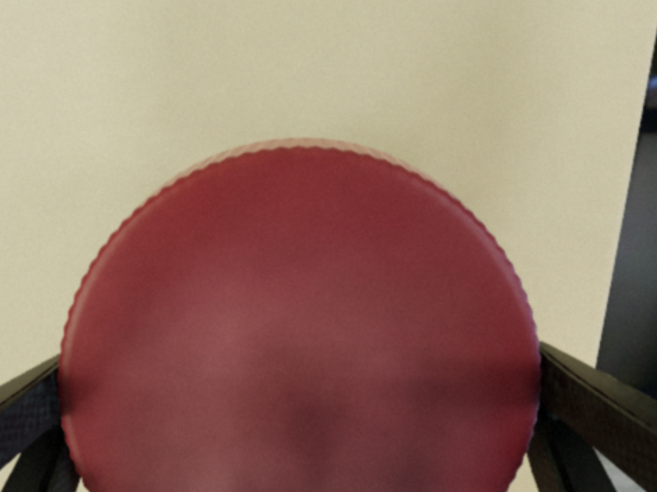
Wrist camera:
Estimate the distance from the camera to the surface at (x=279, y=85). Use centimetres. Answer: Approx. 16.8cm.
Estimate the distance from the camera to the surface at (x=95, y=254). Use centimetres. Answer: Approx. 17.9cm.
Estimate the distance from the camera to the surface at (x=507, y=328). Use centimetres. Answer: Approx. 8.7cm.
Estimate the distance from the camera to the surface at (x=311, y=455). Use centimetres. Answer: Approx. 8.9cm.
